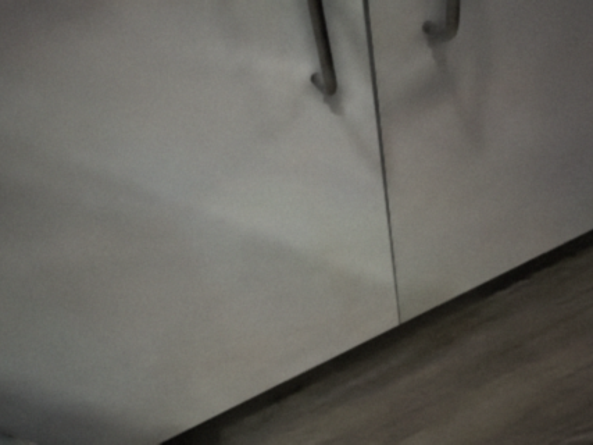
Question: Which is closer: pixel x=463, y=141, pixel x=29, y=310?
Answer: Pixel x=29, y=310 is closer to the camera.

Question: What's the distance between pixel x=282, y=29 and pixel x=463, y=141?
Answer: Somewhere around 8.1 inches.

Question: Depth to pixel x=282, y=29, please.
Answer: It's roughly 9.7 inches from the lens.

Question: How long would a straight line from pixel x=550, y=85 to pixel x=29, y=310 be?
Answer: Roughly 18.4 inches.

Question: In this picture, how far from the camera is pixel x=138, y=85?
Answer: The depth is 9.2 inches.

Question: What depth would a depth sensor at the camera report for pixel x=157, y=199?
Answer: Looks like 11.5 inches.

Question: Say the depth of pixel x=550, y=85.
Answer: Roughly 14.5 inches from the viewpoint.

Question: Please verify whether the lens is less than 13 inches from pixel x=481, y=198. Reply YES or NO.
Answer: NO.

